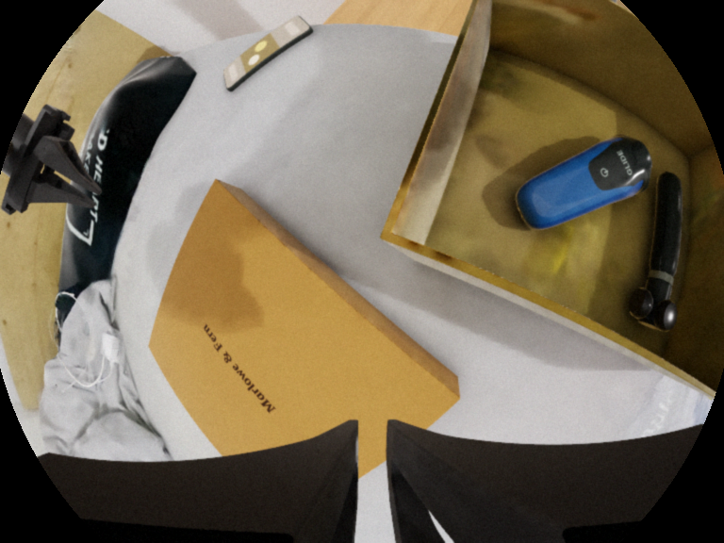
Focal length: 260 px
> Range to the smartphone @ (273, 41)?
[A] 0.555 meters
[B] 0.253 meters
[B]
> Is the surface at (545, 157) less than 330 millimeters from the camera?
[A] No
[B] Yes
[B]
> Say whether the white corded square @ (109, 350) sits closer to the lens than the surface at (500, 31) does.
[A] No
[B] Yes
[A]
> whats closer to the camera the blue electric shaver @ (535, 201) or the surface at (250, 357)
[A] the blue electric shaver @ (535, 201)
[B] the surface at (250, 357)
[A]
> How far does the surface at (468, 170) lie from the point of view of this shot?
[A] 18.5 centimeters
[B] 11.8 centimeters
[A]
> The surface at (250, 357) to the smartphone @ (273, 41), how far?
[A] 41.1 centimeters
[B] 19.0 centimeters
[A]
